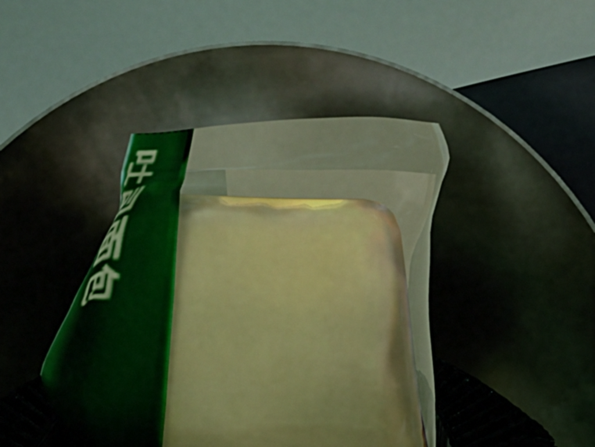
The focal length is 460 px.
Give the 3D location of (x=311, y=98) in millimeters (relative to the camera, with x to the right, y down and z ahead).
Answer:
(7, -63, 235)

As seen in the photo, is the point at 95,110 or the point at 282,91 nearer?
the point at 95,110

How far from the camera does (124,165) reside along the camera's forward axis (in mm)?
158

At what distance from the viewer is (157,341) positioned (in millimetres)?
126

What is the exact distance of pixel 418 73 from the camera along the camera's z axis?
203 millimetres

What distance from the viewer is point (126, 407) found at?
4.73 inches

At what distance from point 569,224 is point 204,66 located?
174 mm

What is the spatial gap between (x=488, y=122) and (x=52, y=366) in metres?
0.186

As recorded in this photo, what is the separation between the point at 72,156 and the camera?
8.69 inches

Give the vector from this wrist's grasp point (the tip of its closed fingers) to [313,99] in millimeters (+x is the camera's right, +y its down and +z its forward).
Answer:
(21, -111, 60)

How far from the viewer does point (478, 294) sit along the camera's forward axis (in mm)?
243

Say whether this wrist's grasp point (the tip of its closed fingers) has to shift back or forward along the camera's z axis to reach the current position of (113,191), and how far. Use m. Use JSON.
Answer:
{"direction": "forward", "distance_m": 0.070}

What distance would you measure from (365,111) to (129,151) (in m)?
0.122

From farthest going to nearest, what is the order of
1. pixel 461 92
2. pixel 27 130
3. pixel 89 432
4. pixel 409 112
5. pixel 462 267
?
1. pixel 461 92
2. pixel 462 267
3. pixel 409 112
4. pixel 27 130
5. pixel 89 432

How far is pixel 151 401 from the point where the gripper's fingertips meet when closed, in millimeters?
60

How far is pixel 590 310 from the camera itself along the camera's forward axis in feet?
0.630

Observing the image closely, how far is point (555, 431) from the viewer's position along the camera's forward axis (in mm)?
203

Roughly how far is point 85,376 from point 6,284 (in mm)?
125

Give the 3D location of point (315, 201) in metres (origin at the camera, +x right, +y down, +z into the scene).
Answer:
(0.005, -0.006, 0.136)

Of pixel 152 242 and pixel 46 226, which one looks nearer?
pixel 152 242

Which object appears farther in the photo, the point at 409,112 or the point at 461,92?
the point at 461,92

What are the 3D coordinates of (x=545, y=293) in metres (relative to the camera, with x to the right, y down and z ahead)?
(0.114, 0.032, 0.213)

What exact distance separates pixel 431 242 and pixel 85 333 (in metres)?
0.186

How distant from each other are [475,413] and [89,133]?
197 millimetres

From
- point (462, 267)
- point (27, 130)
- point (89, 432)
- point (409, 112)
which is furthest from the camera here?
point (462, 267)

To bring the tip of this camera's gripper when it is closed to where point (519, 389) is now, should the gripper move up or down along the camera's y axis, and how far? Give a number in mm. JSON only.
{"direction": "down", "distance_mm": 31}

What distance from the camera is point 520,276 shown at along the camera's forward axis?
0.223m
